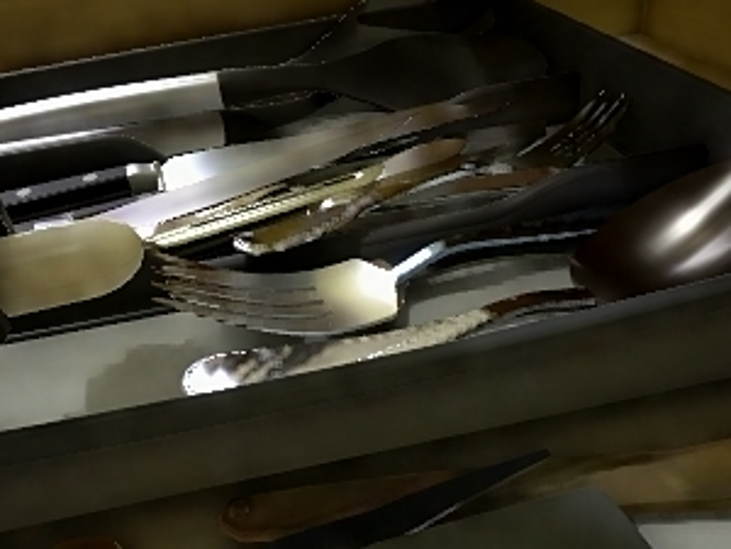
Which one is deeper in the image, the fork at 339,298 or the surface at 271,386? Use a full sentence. Ranking the surface at 271,386 and the fork at 339,298 by depth, the farther comes out as the fork at 339,298.
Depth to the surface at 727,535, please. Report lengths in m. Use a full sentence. The surface at 727,535 has a depth from the camera of 0.194 meters.
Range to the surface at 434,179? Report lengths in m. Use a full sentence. Judging by eye, the surface at 434,179 is 0.311 meters from the camera.
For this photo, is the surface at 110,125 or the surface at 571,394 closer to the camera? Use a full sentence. Of the surface at 110,125 and the surface at 571,394, the lower depth value goes to the surface at 571,394.
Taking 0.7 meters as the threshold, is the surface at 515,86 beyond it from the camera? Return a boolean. false
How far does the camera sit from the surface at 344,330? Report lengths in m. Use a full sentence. The surface at 344,330 is at a depth of 0.247 meters.
